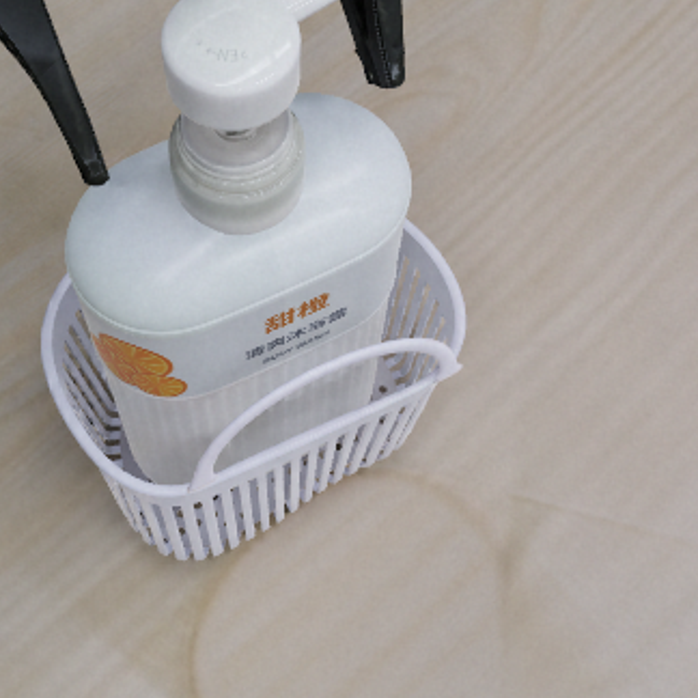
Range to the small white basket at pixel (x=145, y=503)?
41.0 cm.
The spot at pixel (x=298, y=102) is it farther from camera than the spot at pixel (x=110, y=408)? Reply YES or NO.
NO.
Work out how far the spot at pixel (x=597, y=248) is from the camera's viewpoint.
54.0 cm.
